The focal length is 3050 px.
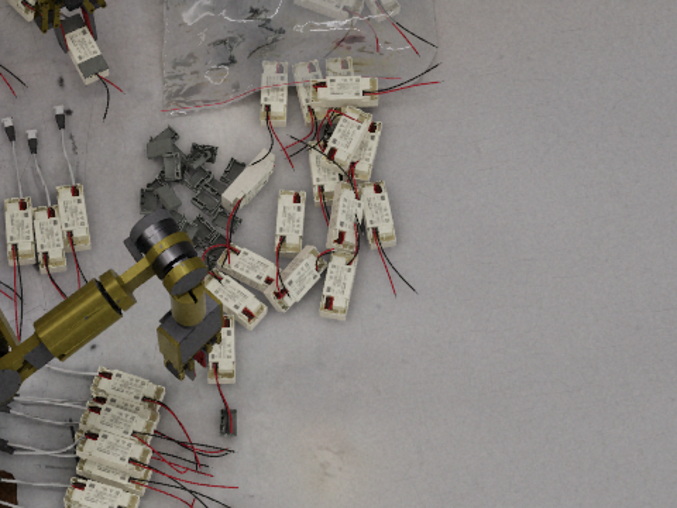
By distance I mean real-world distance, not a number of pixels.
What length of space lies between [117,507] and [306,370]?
35.3 cm

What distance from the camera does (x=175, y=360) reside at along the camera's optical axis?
4278mm

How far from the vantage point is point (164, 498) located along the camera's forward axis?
4.414 metres

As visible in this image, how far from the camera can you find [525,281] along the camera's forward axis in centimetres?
456.9

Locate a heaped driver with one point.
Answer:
(342, 212)

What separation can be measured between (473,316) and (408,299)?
100 mm

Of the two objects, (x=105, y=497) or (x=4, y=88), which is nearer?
(x=105, y=497)

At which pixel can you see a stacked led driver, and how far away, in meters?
(100, 418), 4.404 meters

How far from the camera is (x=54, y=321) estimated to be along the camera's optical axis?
4095 mm

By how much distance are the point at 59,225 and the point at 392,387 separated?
556 millimetres

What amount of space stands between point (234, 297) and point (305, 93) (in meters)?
0.356

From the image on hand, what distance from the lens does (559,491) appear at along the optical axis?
4430 millimetres

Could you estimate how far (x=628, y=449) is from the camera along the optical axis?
445.9cm

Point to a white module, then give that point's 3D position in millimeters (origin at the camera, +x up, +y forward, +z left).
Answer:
[216, 373], at (-175, 4470, 179)

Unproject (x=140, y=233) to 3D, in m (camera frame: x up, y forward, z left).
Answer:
(0.027, 4.096, 0.266)

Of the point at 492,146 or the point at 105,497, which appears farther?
the point at 492,146

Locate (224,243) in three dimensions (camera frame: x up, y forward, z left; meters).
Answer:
(0.016, 4.585, 0.171)

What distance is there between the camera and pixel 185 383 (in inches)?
176.78

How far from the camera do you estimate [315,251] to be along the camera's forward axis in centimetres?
455.2
